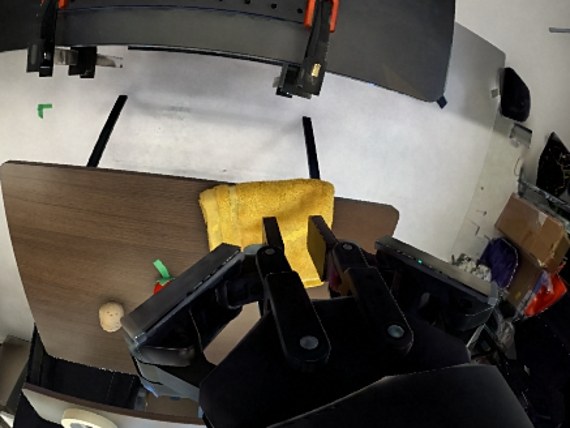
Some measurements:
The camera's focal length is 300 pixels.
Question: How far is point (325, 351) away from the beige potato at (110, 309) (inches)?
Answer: 17.8in.

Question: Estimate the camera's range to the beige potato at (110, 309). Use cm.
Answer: 40.1cm.

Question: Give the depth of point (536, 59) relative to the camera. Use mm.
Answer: 1114mm.

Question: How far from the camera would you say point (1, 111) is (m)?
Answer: 0.768m.

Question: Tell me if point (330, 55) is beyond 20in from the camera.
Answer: No.

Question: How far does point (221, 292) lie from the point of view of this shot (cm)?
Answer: 11.8cm.

